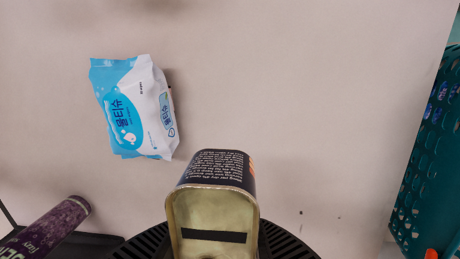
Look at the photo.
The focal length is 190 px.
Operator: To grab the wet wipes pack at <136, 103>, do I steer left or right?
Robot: left
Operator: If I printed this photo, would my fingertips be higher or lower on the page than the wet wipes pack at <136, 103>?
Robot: lower
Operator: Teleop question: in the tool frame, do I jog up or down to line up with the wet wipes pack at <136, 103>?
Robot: up
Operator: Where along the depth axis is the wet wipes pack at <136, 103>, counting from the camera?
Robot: about 0.215 metres
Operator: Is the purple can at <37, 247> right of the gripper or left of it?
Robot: left
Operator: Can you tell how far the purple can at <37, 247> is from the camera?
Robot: about 0.288 metres
